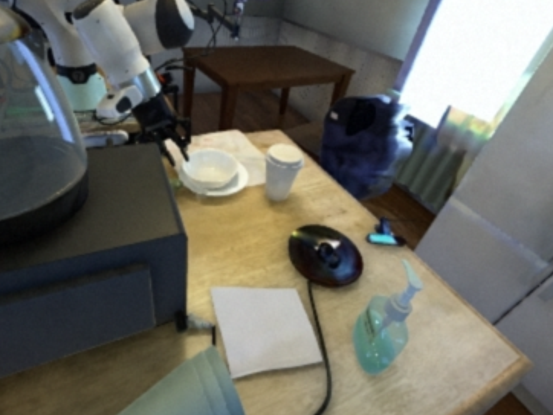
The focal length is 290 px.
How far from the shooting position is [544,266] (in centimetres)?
122.2

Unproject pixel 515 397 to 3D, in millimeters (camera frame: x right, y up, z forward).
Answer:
(969, -757, 1515)

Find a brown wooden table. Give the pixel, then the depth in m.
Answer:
[309, 69], 2.211 m

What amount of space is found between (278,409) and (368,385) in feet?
0.441

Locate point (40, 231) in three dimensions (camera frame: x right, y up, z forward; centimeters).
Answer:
(-24.2, -2.0, 27.2)

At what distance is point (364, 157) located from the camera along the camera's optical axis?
1641 mm

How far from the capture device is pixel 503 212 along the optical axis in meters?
1.302

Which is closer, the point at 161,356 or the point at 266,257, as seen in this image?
the point at 161,356

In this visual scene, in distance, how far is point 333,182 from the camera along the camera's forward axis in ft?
2.693

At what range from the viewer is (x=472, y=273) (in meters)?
1.481

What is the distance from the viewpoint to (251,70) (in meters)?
1.959

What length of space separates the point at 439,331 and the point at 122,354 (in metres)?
0.497

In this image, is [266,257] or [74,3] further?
[74,3]

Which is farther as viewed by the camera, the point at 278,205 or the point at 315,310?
the point at 278,205

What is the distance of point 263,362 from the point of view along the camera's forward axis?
0.447 meters

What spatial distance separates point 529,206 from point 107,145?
143.5 centimetres

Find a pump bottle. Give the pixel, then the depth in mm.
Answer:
[368, 330], 454 mm

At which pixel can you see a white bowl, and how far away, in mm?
[203,160], 735 mm

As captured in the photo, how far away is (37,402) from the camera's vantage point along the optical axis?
1.174 feet

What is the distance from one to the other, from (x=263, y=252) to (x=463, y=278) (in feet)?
4.203
